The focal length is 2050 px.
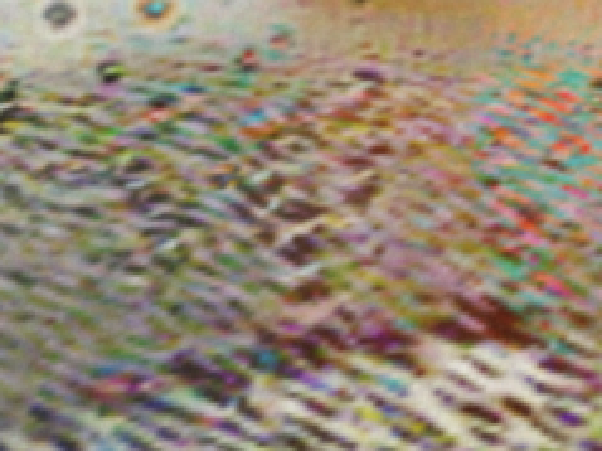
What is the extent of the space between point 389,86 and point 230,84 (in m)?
0.020

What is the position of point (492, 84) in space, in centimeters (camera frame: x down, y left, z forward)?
(-1.8, -2.4, 25.6)

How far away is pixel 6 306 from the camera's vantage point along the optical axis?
0.696ft

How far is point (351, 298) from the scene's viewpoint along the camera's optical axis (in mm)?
208

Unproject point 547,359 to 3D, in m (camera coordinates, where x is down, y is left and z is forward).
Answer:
(0.013, -0.023, 0.194)

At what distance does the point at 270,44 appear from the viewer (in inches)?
10.50

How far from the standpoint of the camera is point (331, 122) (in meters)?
0.249

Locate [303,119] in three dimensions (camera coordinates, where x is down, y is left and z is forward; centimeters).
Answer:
(-1.3, 0.0, 25.1)

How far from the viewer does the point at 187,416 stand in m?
0.189

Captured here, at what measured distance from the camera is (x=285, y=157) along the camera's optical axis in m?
0.241

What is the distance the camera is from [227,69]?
0.866 feet

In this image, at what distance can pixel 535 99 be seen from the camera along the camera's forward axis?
0.251 m

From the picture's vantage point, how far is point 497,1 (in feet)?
0.878
